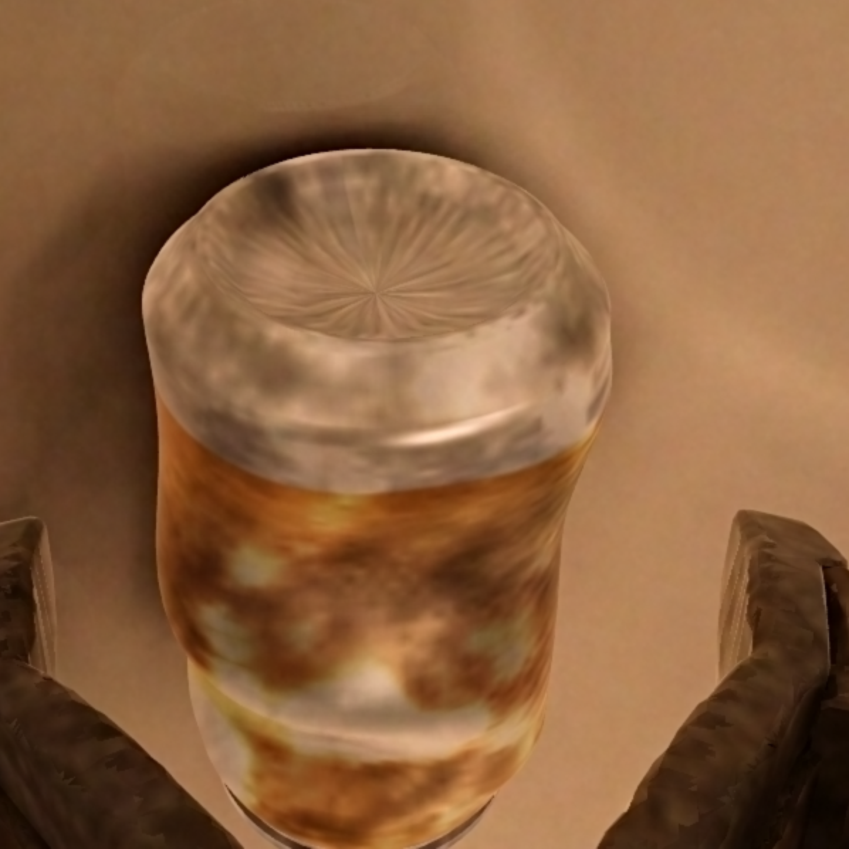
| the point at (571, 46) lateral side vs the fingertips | Right. |
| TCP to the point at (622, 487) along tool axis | 45 millimeters. |
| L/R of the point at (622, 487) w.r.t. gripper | Right. |
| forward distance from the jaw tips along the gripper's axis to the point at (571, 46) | 20 millimeters. |
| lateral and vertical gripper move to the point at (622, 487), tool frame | Right: 52 millimeters; down: 22 millimeters. |
